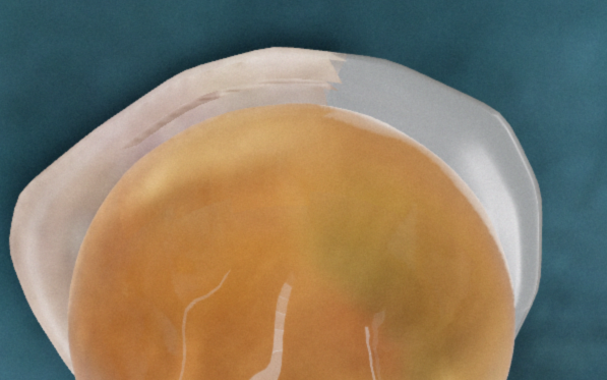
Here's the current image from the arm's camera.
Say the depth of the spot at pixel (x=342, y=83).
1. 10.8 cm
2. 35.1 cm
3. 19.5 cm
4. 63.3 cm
1.
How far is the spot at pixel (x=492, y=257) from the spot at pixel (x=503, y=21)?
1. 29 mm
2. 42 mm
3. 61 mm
2.
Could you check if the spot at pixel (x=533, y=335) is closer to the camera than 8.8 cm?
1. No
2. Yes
1.
